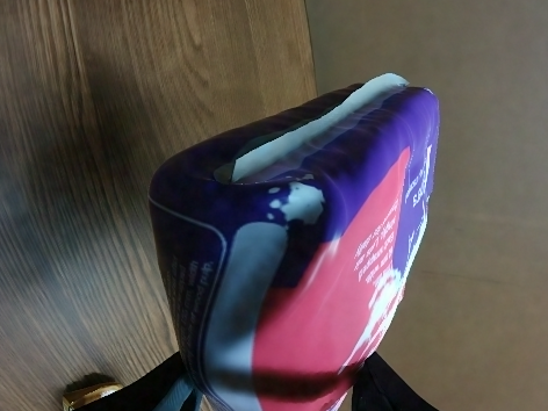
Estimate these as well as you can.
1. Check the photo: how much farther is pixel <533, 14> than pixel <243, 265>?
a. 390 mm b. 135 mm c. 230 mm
c
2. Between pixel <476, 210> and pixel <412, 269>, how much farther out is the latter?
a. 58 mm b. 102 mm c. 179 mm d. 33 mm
b
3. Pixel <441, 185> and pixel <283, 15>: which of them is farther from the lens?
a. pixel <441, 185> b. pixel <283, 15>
a
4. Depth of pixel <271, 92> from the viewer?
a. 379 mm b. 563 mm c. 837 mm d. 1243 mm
a
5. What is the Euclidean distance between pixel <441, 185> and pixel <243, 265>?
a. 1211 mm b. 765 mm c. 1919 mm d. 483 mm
d
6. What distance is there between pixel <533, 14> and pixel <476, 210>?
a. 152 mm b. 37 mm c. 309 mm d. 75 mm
c
